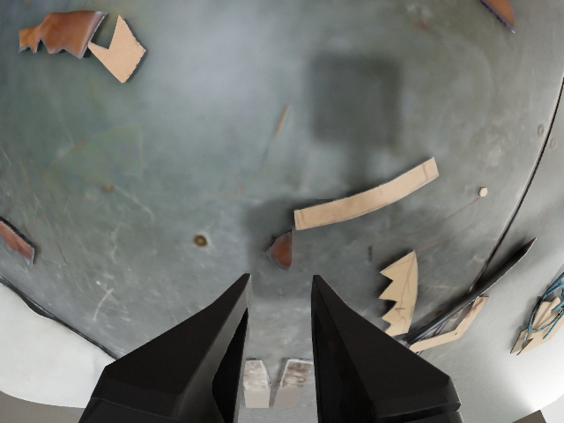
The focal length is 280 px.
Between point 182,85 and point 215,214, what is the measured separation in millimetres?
72

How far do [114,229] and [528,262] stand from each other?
330 millimetres

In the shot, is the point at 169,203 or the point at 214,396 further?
the point at 169,203

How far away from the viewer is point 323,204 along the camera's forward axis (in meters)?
0.146

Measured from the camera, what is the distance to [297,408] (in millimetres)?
269

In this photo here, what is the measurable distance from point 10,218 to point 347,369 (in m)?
0.267

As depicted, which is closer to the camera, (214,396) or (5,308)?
(214,396)

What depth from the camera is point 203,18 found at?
4.14 inches

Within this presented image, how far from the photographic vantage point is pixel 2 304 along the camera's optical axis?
173 mm

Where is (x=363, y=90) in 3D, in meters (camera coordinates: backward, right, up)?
(-0.121, 0.040, 0.059)

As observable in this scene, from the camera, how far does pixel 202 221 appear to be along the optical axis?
15.4 cm

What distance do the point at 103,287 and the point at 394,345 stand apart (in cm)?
21.2

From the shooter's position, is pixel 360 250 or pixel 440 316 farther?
pixel 440 316

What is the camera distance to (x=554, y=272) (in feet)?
0.603

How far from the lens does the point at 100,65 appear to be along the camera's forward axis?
112 millimetres

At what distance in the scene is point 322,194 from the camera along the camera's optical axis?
0.481 ft

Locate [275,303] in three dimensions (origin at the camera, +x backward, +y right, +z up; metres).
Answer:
(-0.183, -0.005, -0.063)

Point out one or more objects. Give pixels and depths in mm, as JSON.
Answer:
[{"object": "small brown leather scrap", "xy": [61, 37], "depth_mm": 97}, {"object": "curved tan strip", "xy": [336, 213], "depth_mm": 148}, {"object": "tan zigzag scrap", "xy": [408, 291], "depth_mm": 176}, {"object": "small triangular scrap", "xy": [278, 249], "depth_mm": 160}, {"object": "small tan notched leather scrap", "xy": [123, 40], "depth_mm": 104}, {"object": "grey mottled strip", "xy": [255, 374], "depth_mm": 224}]
